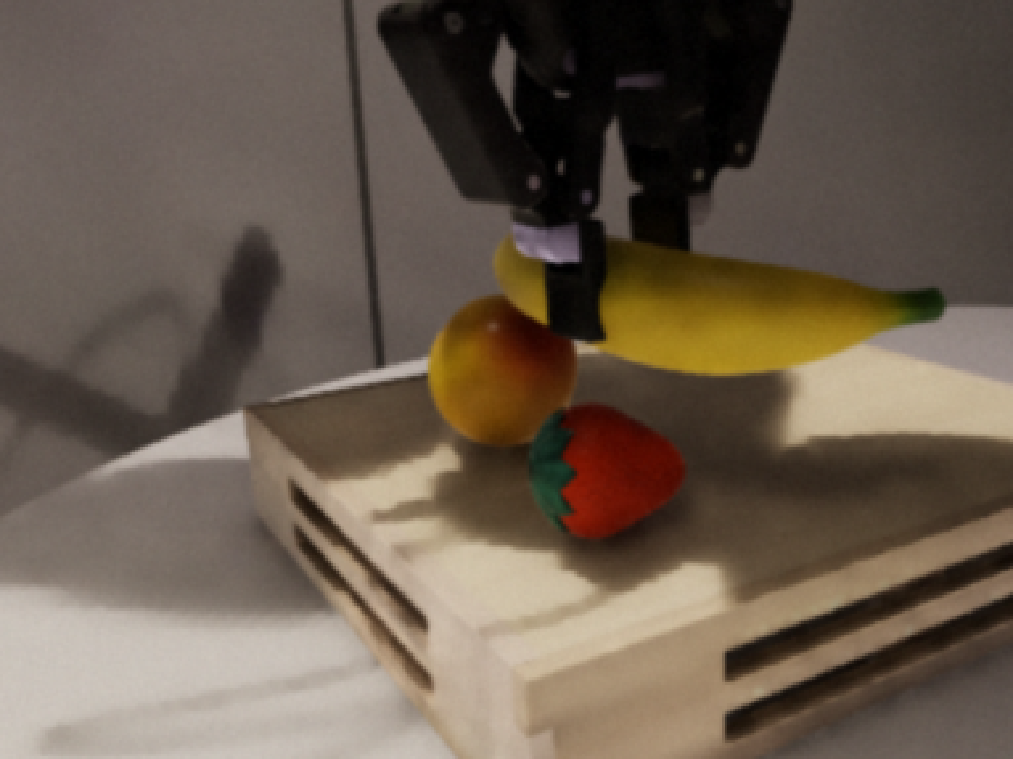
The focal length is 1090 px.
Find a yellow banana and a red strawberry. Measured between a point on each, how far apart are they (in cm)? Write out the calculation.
Yellow banana: pixel (707, 292), depth ≈ 30.1 cm
Red strawberry: pixel (591, 474), depth ≈ 33.3 cm
Offset across the image ≈ 6.3 cm
Depth offset = 33.3 - 30.1 = 3.2 cm
Distance = √(offset across the image² + depth offset²) = √(6.3² + 3.2²) = 7.1 cm
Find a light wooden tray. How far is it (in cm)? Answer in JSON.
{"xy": [487, 636], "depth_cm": 29.6}
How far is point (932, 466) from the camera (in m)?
0.407
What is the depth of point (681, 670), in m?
0.302
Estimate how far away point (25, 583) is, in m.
0.457
